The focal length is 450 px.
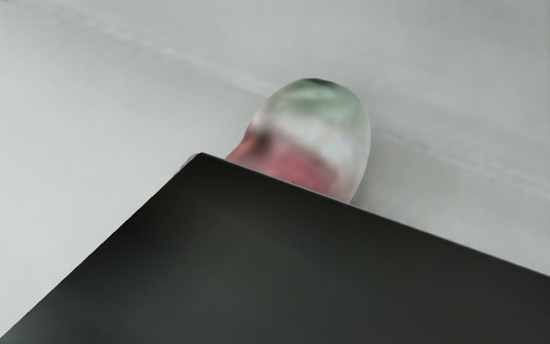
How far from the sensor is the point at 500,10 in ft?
0.481

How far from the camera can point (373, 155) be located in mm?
204

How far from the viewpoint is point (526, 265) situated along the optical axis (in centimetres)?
16.6

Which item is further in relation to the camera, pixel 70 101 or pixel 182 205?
pixel 70 101

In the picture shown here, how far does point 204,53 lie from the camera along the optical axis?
0.242 metres

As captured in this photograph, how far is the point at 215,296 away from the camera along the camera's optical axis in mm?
73

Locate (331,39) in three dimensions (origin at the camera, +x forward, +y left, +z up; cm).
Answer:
(19.1, -2.4, 5.7)

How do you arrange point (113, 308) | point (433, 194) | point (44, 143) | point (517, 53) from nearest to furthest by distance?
point (113, 308)
point (517, 53)
point (433, 194)
point (44, 143)

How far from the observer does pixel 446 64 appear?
0.560ft

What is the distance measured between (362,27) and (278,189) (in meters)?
0.114

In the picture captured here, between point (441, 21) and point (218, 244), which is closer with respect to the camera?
point (218, 244)

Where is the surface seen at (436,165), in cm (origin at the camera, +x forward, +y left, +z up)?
(19.8, -7.2, 0.3)

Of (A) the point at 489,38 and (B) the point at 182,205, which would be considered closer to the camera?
(B) the point at 182,205

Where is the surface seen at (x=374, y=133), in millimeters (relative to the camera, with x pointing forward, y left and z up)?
(211, -47, 18)

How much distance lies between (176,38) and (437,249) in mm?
202

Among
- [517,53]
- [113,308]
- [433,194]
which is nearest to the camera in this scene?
[113,308]

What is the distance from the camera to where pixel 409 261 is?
0.270ft

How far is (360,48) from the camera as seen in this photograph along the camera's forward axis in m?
0.186

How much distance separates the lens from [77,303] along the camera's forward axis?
0.069 meters

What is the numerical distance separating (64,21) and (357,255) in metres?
0.277

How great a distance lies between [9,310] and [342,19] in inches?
6.71

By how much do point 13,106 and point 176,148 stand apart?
0.325 feet

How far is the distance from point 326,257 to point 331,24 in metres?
0.131
